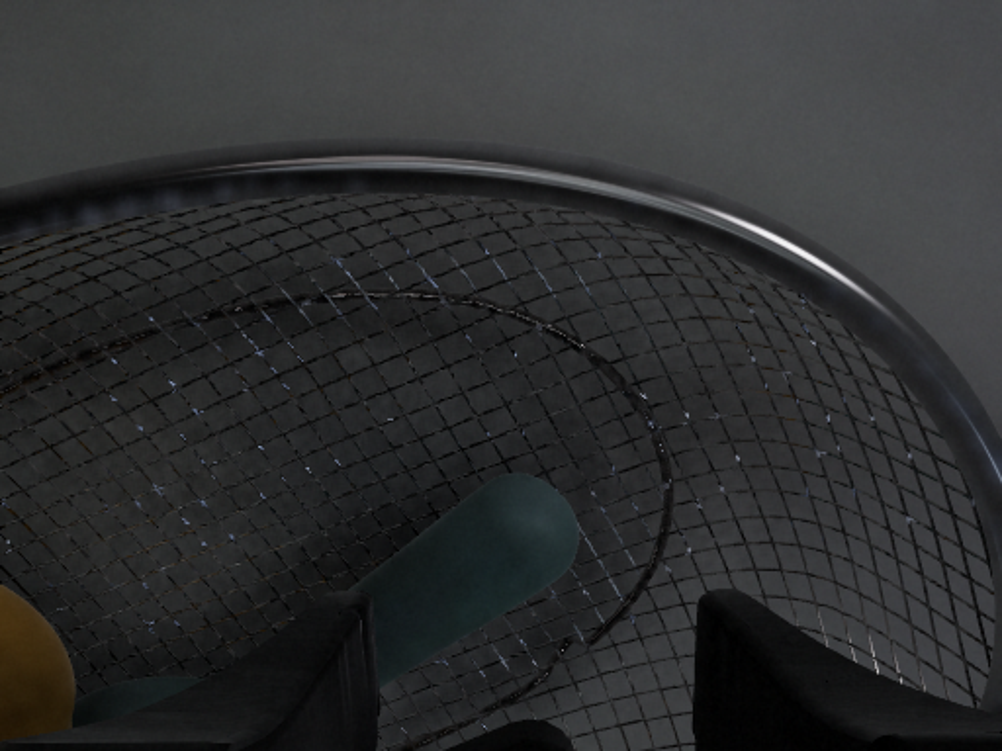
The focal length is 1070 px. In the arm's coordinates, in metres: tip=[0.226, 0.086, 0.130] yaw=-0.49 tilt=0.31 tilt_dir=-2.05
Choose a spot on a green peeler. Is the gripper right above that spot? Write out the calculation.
Green peeler: at (501, 530)
Where the gripper would land: (520, 379)
Error right in the image ~ -0.004 m
Error up in the image ~ -0.014 m
Image right, in the arm's axes = (cos(yaw), sin(yaw)) = (cos(-0.49), sin(-0.49)) = (0.882, -0.471)
Image up, in the arm's axes = (-sin(yaw), cos(yaw)) = (0.471, 0.882)
Move = error right * image right + error up * image up = -0.004 * (0.882, -0.471) + (-0.014) * (0.471, 0.882) = (-0.010, -0.010) m
Goal = tip + move = (0.226, 0.086) + (-0.010, -0.010) = (0.216, 0.076) m
Distance to move = sqrt((-0.010)**2 + (-0.010)**2) = 0.014 m
Lined up (within 0.02 m)? 0.014 < 0.02, so yes
